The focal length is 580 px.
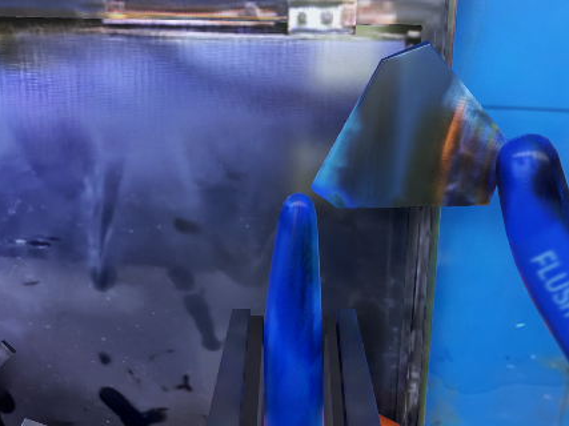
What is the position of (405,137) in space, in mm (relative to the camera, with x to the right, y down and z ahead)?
(24, -15, 113)

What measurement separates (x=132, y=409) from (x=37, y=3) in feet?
0.411

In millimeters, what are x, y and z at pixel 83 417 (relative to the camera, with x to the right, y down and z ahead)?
(-67, 68, 194)

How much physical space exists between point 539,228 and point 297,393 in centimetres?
6.2

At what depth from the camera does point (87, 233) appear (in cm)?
17.2

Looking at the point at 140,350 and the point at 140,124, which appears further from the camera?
the point at 140,350

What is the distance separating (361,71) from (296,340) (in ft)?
0.226

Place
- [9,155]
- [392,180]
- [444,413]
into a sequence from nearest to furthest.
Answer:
[392,180] < [9,155] < [444,413]

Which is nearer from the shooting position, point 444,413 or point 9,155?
point 9,155

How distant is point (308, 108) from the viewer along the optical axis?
0.152 metres

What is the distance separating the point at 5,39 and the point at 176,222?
0.066 m

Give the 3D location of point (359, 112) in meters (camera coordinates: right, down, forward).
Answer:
(0.014, -0.019, 0.113)

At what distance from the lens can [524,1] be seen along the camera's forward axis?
145mm

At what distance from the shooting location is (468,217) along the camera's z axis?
0.541 feet

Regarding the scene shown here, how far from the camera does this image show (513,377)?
0.590ft

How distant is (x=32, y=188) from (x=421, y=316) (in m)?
0.119

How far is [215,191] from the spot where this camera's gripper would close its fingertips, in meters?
0.050

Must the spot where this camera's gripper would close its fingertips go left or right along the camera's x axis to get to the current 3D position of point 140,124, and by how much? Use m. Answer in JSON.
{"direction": "left", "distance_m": 0.041}

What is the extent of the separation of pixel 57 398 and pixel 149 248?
6.6 centimetres

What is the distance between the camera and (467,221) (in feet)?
0.543

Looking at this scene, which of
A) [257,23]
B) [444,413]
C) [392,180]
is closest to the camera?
[392,180]

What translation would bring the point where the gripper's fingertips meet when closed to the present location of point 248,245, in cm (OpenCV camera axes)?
(-1.2, -2.3, 2.9)

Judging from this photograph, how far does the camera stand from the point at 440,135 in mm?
112

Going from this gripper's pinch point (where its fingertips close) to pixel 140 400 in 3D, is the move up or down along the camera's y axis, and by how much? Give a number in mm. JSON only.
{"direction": "down", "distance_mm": 28}

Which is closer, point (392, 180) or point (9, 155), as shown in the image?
point (392, 180)

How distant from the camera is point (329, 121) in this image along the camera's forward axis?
0.152m

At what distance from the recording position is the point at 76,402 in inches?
7.58
